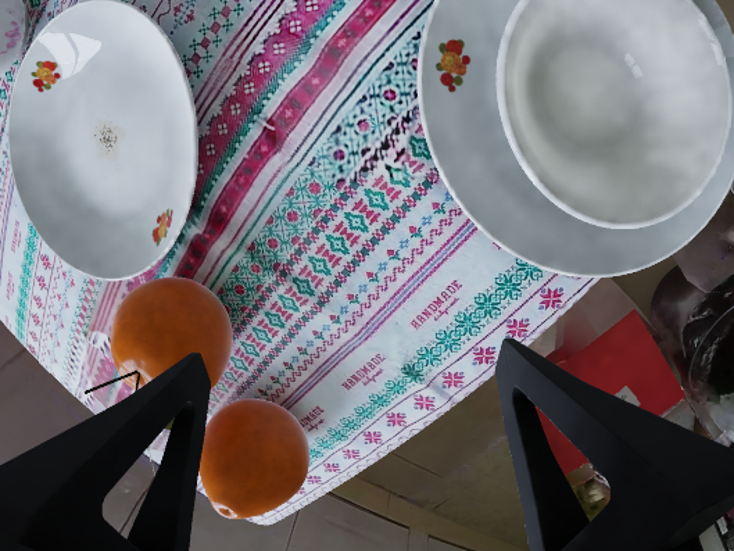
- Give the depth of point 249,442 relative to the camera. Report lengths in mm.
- I'd estimate 233 millimeters.
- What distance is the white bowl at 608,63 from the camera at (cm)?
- 15.4 centimeters, roughly.
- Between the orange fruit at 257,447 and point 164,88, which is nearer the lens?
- The nearer one is point 164,88.
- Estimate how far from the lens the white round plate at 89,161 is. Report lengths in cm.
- Close to 22.3 centimeters.
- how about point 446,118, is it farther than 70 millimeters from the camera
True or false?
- true
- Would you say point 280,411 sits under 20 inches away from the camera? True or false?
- true
